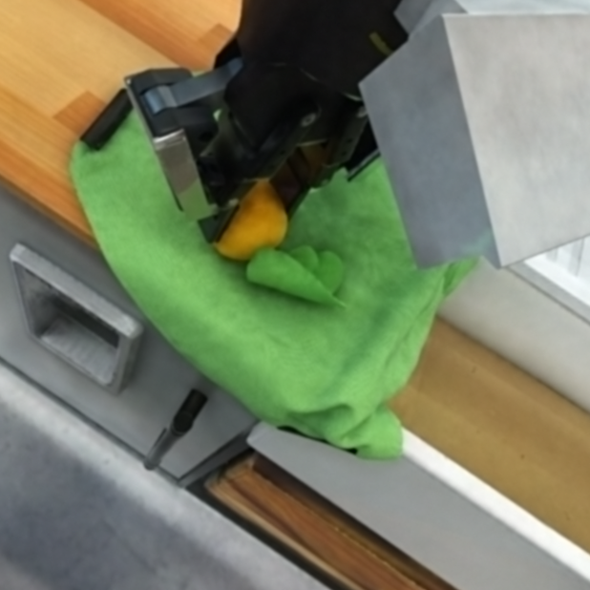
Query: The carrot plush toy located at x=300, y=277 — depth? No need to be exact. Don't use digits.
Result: twenty-six centimetres
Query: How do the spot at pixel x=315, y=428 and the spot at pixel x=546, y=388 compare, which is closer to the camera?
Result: the spot at pixel x=315, y=428
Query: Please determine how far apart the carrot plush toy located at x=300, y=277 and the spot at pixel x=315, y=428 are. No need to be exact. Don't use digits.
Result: eight centimetres
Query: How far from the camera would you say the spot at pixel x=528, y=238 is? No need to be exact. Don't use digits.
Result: eight centimetres
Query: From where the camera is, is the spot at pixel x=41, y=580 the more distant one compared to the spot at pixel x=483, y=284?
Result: yes
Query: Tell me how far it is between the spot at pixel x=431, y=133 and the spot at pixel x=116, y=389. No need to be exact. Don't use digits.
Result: forty-six centimetres
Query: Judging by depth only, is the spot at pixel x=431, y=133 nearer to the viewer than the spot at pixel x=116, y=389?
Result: yes
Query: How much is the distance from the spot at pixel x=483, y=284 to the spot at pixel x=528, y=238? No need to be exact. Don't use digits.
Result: thirty-four centimetres
